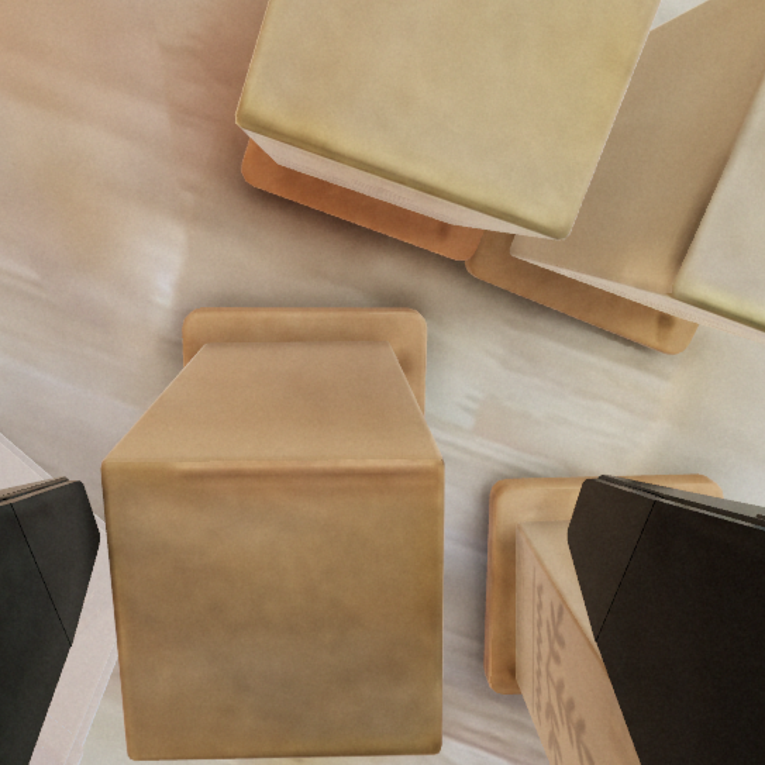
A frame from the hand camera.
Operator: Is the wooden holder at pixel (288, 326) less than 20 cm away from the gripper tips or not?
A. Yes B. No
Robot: A. Yes
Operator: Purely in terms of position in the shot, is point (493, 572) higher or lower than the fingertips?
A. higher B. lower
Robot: B. lower
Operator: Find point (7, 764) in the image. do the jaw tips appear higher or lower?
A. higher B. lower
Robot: A. higher
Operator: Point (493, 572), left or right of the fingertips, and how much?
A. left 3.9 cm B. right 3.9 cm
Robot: B. right 3.9 cm
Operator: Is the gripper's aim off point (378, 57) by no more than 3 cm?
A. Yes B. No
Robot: B. No
